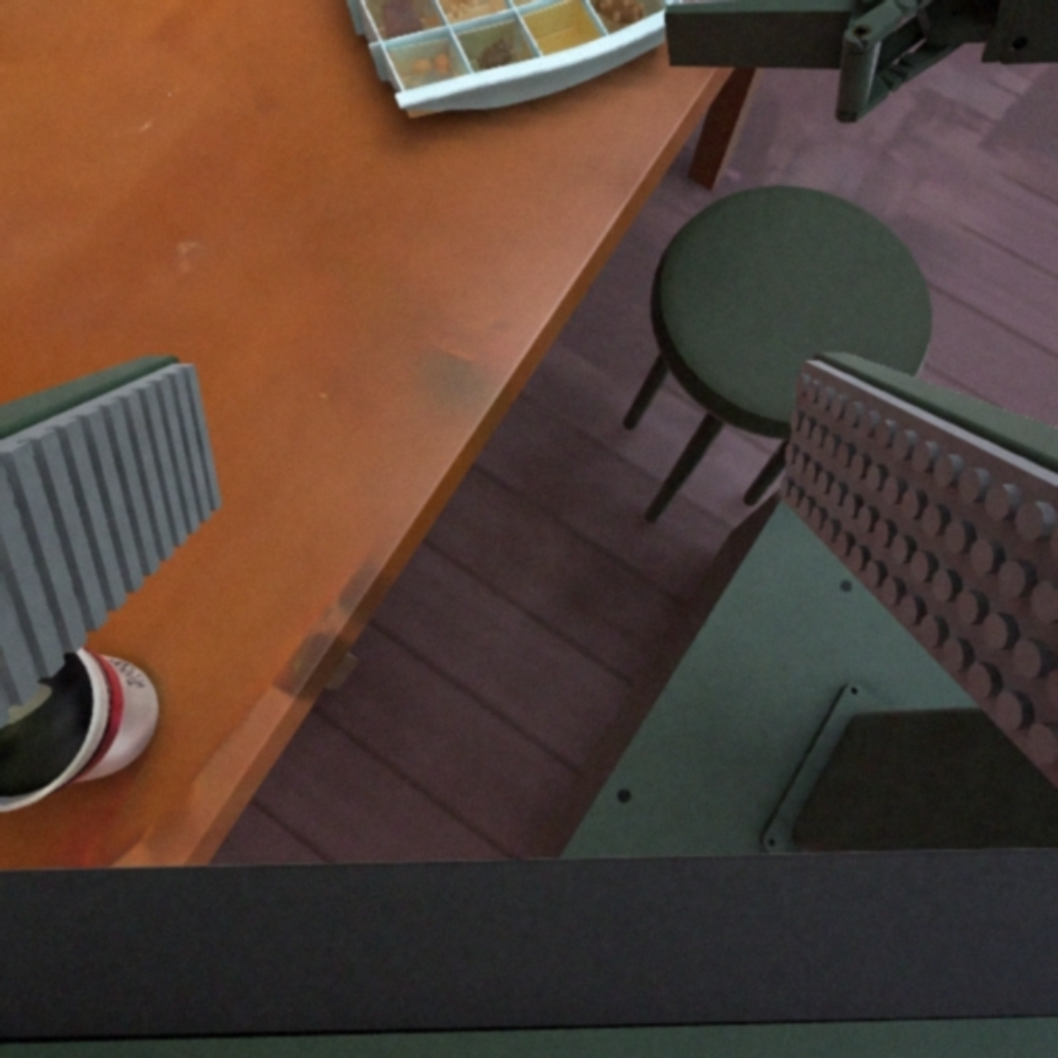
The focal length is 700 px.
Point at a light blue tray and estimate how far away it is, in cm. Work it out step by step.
Pixel: (622, 47)
Edge pixels: (372, 56), (636, 56)
Span in the image = 636 − 372 = 264 px
Actual span ≈ 13.1 cm
Depth = focal length × actual span ÷ span in the image = 700 × 13.1 ÷ 264 = 34.7 cm
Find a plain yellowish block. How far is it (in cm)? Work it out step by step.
Pixel: (548, 22)
Edge pixels: (531, 36), (589, 16)
Span in the image = √((589 − 531)² + (36 − 16)²) = 61 px
Actual span ≈ 3.1 cm
Depth = focal length × actual span ÷ span in the image = 700 × 3.1 ÷ 61 = 35.6 cm
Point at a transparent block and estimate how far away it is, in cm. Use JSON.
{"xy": [419, 70], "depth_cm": 33.3}
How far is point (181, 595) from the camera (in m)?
0.283
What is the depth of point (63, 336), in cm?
31.3
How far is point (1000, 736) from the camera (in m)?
0.451
